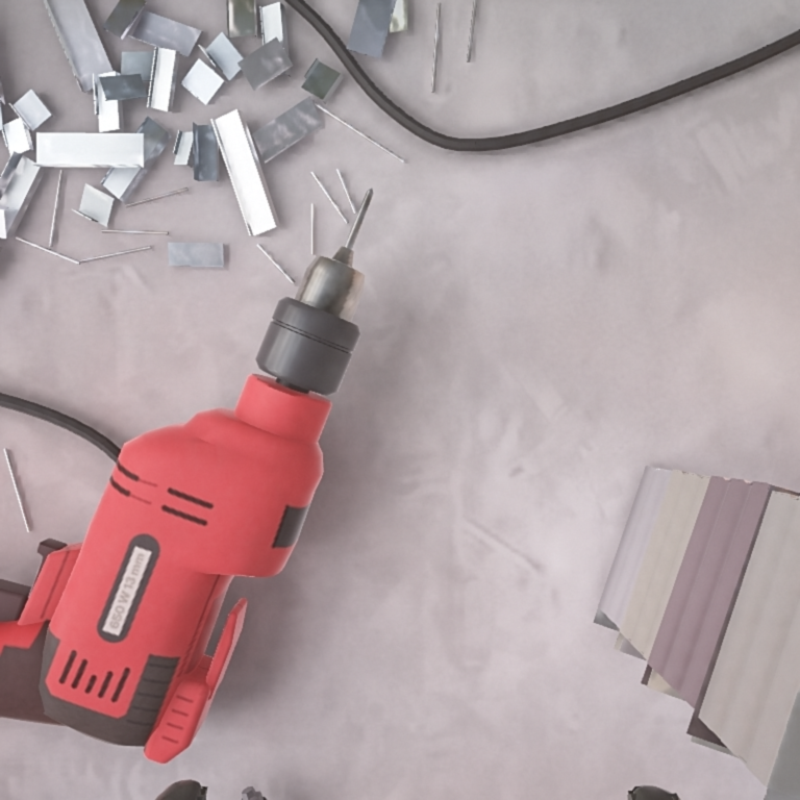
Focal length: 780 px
Measured across, the metal offcut at pixel (247, 189) comes to 1.7 centimeters.
Along the camera's viewing axis, the red power drill at pixel (182, 492) is 31.9 centimeters out.
Of the metal scrap at pixel (47, 148) and the metal strip group at pixel (745, 501), the one farther from the camera is the metal scrap.
Looking through the camera, the metal offcut at pixel (247, 189) is about 38.8 centimeters away.
The longest visible dimension of the metal offcut at pixel (247, 189) is 6.0 centimeters.
